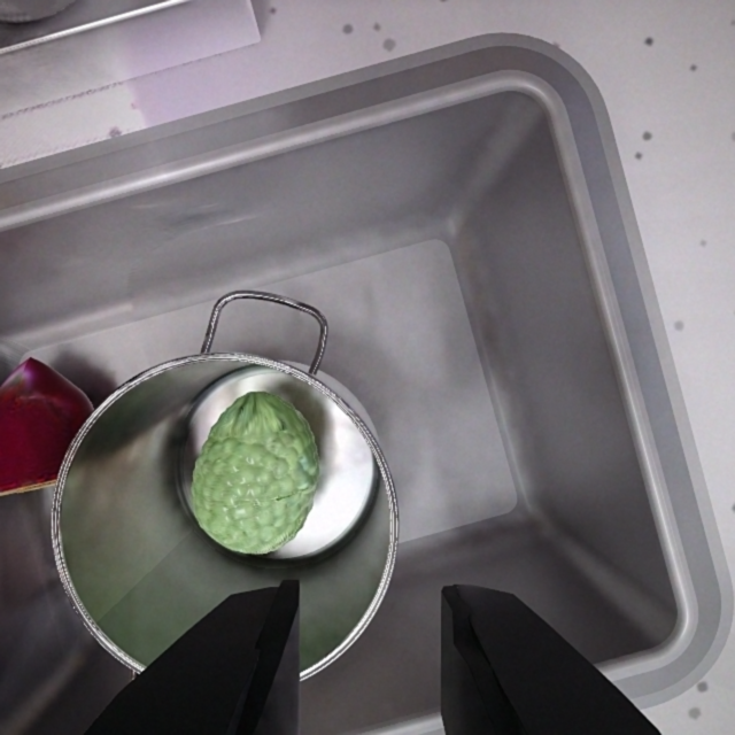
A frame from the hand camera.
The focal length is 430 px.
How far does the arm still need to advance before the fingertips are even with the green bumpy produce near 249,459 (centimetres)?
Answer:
5.6 cm forward.
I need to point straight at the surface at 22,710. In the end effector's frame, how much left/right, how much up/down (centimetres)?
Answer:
Go 12.5 cm left and 7.5 cm down.
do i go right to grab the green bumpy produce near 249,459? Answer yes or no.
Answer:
No.
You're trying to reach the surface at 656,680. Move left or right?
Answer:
The surface at 656,680? right.
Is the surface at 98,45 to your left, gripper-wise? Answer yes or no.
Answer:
Yes.
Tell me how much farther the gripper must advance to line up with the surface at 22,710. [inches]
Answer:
Roughly 2.9 in.
